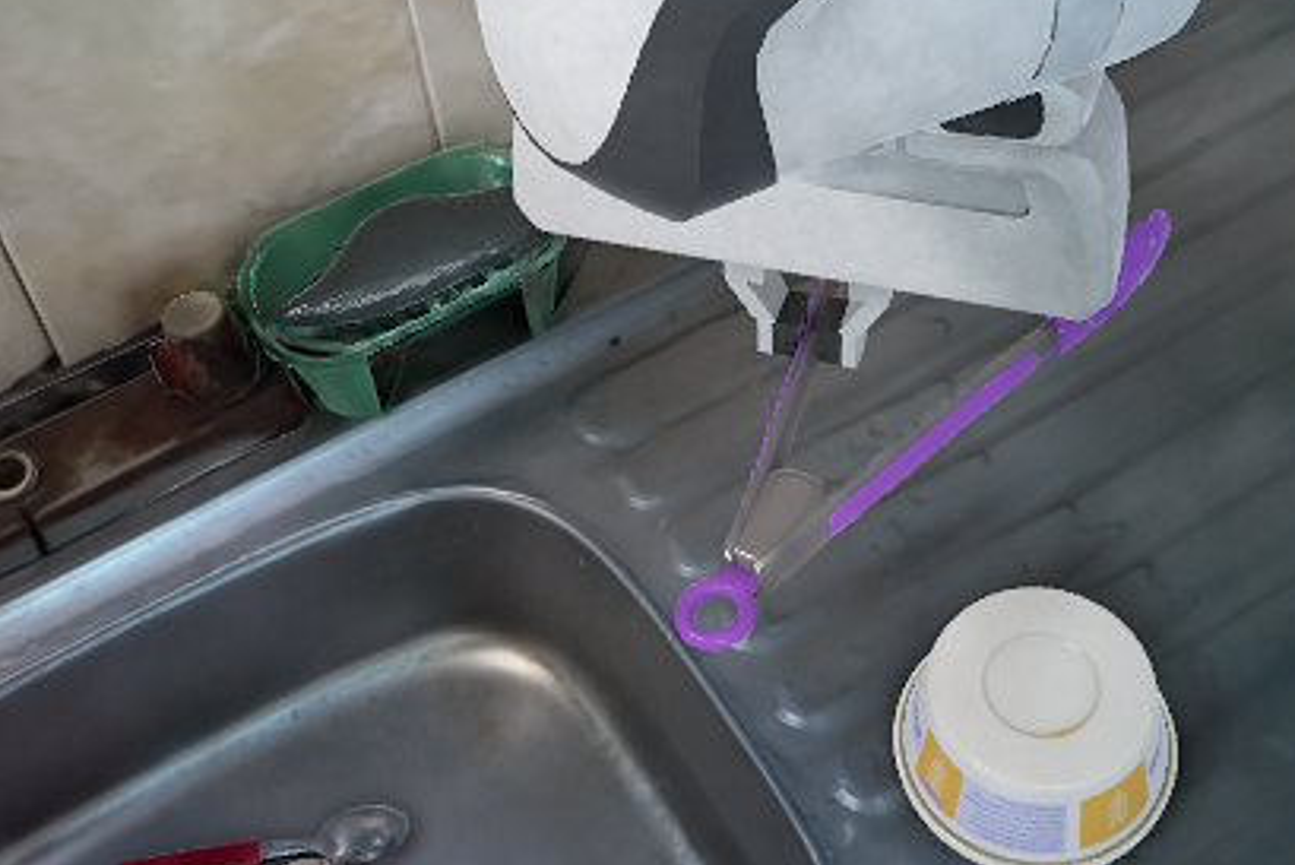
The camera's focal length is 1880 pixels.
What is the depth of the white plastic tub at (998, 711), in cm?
71.0
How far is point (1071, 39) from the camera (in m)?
0.430
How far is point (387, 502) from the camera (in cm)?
85.1
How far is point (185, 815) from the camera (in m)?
0.866
